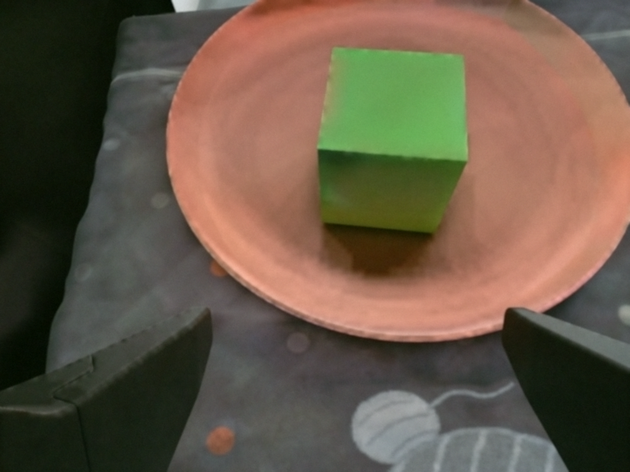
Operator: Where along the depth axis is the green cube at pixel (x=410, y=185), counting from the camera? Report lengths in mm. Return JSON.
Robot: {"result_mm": 150}
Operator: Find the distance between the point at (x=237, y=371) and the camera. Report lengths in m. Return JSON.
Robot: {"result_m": 0.16}
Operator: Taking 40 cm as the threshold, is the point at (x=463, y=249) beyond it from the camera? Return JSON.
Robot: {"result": false}
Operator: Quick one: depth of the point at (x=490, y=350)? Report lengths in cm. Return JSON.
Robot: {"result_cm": 16}
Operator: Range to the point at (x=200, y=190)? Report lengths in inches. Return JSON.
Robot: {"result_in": 7}
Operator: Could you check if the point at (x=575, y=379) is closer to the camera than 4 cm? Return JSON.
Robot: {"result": false}
